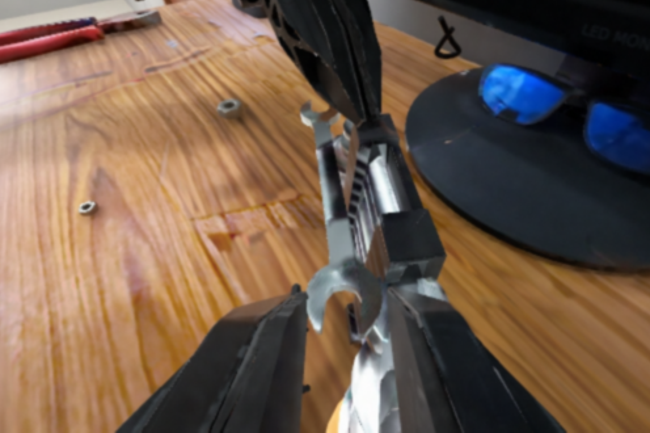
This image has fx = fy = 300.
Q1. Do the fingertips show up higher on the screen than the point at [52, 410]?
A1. Yes.

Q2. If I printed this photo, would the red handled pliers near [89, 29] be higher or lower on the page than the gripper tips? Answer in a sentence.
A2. The red handled pliers near [89, 29] is higher in the photo.

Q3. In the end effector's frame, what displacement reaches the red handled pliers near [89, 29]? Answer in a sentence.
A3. The fingertips need to go 29.1 cm left, 15.3 cm up and 30.0 cm forward.

